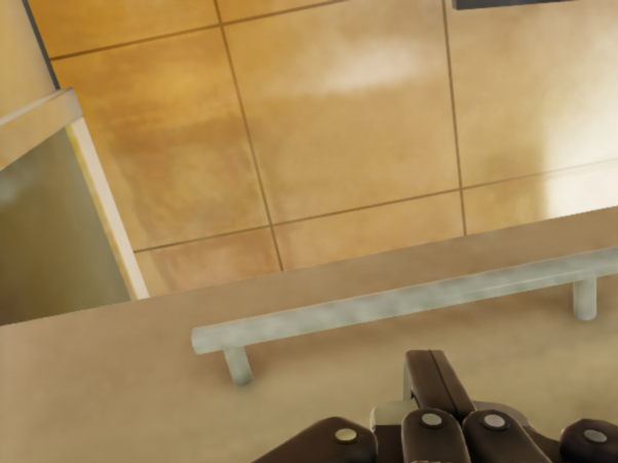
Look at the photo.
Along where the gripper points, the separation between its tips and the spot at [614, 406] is 4.6 centimetres.
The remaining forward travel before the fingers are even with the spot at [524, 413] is 5.1 centimetres.
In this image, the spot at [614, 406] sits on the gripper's right.
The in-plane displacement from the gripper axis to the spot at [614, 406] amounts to 8.2 centimetres to the right and 3.3 centimetres down.
